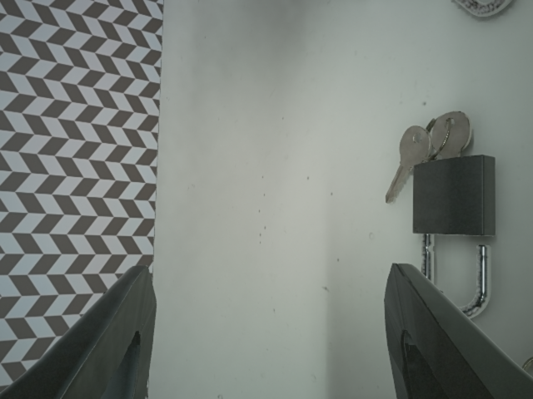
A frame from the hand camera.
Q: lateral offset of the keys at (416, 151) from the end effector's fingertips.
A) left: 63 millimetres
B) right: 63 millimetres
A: B)
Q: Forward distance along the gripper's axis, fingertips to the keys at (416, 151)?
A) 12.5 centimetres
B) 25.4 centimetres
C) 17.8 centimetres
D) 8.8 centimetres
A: D)
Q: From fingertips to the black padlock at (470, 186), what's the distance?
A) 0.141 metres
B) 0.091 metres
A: B)
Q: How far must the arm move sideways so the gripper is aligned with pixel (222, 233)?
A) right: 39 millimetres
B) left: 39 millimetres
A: B)
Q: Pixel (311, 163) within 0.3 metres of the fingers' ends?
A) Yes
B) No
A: A)
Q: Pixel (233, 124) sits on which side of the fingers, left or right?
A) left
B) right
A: A)
